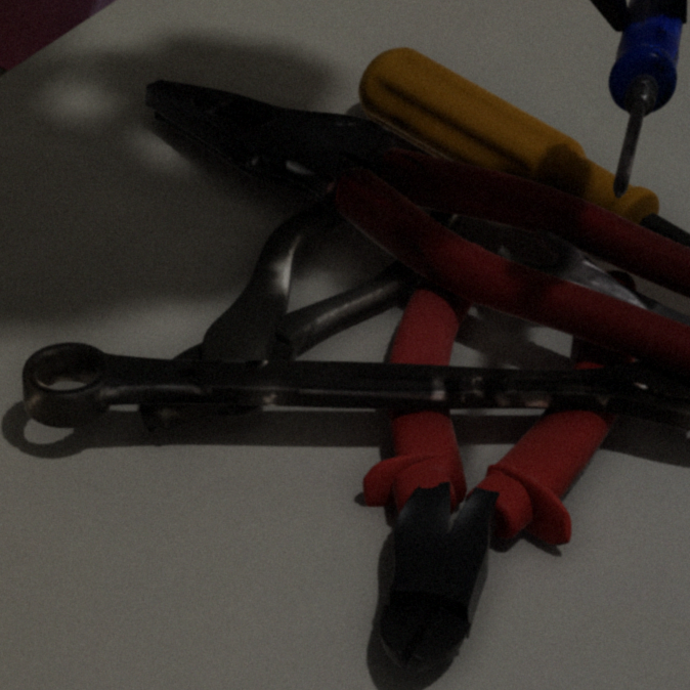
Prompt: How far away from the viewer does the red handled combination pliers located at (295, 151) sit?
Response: around 62.7 cm

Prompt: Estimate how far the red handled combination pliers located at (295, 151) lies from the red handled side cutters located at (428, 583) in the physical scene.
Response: around 16.2 cm

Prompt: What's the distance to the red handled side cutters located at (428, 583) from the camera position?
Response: around 50.5 cm

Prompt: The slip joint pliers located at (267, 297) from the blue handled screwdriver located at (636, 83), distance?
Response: around 12.1 cm

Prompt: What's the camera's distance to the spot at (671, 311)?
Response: around 58.5 cm

